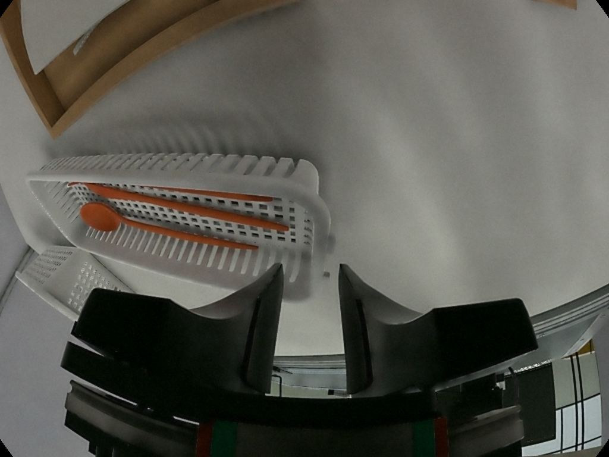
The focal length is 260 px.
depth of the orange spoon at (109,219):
19.9 cm
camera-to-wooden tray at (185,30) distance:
6.4 cm
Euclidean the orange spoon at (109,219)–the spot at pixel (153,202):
8.5 cm
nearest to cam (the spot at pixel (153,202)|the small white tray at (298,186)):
The small white tray at (298,186)
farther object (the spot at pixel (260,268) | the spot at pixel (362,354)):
The spot at pixel (260,268)
